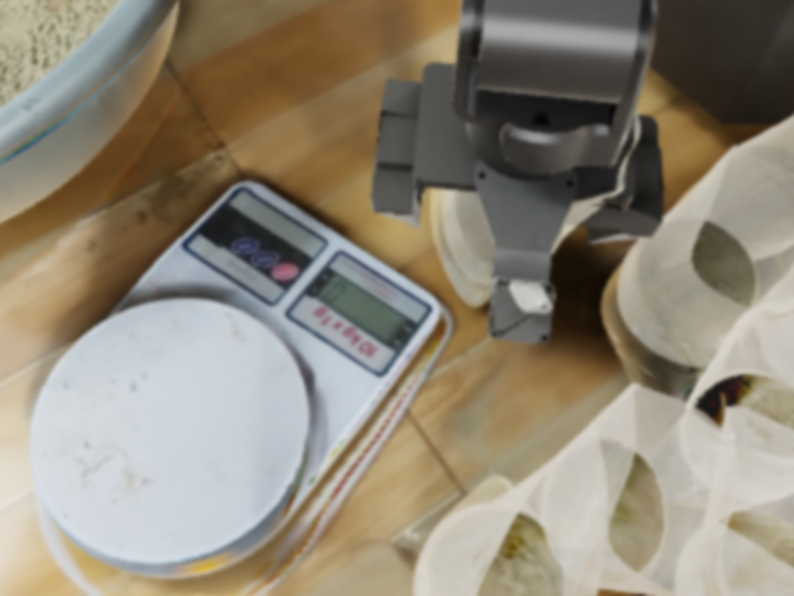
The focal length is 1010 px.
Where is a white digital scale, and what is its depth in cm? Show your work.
Position in the image: (190, 382)
Edge pixels: (86, 553), (336, 232)
Size in the image = √((336 − 86)² + (553 − 232)²) = 407 px
Actual size ≈ 21.3 cm
Distance from the camera = focal length × actual size ÷ size in the image = 1010 × 21.3 ÷ 407 = 52.9 cm
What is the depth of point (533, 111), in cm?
41.5
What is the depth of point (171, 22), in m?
0.573
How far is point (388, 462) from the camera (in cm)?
56.0
